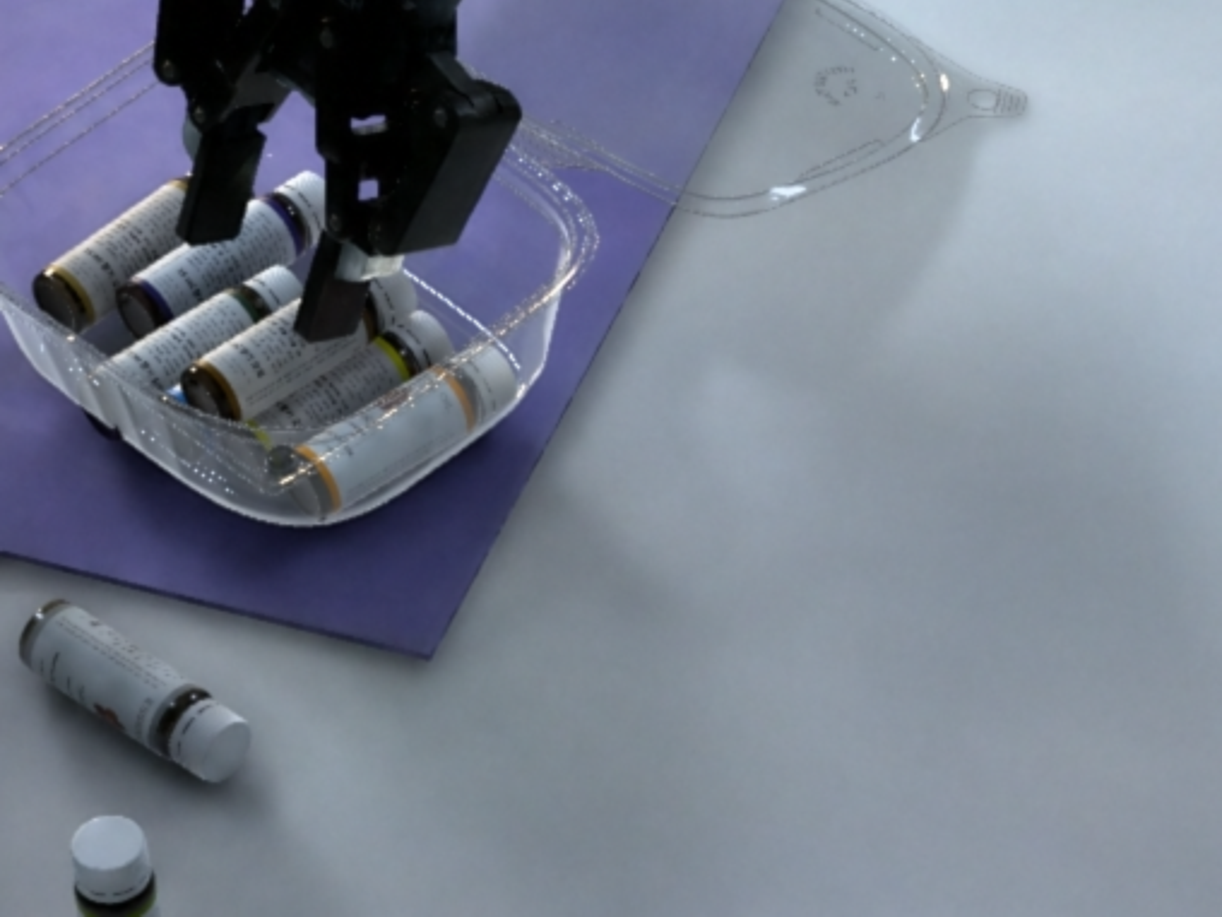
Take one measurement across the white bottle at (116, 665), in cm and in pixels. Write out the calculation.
Actual span: about 2.3 cm
Edges: (89, 708), (131, 642)
Span in the image = sqrt((131 - 89)^2 + (708 - 642)^2) = 78 px
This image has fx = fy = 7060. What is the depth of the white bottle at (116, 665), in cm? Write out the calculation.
Distance = focal length * actual span / span in the image = 7060 * 2.3 / 78 = 208.2 cm
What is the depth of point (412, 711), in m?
2.14
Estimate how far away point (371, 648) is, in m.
2.16
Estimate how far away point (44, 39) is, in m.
2.36
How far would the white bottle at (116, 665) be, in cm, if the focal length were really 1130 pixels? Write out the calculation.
Distance = focal length * actual span / span in the image = 1130 * 2.3 / 78 = 33.3 cm
